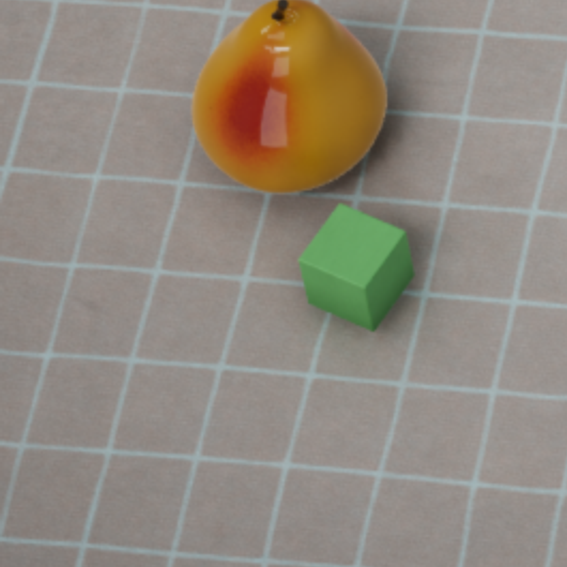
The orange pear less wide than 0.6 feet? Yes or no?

Yes

